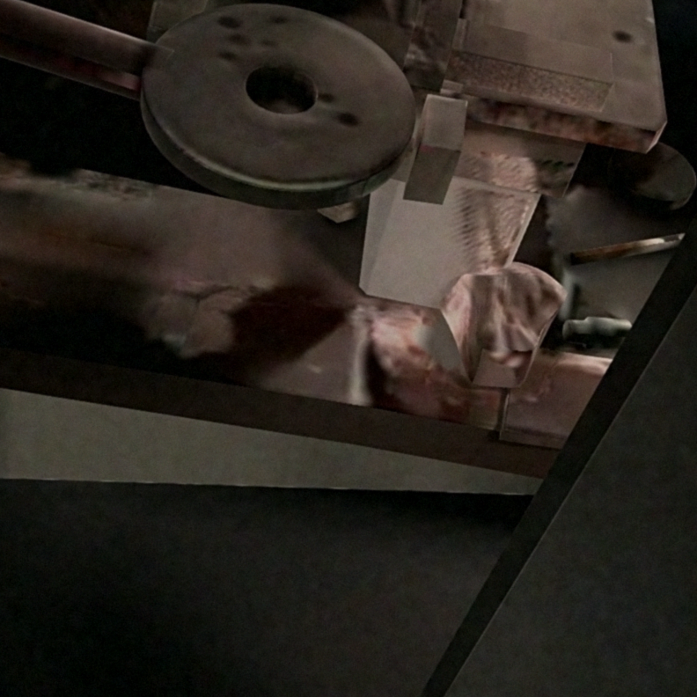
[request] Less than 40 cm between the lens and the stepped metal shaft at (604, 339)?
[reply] No.
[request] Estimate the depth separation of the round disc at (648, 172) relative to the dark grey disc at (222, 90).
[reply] 33.5 cm.
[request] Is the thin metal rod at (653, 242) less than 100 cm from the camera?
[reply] Yes.
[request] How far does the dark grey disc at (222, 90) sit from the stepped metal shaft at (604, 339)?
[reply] 31.5 cm.
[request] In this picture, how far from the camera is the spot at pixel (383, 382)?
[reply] 64.2 cm.
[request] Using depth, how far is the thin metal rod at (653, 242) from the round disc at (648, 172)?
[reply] 5.6 cm.
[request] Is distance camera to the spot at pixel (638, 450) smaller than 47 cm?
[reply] Yes.
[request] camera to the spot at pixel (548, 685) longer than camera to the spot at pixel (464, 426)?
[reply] No.
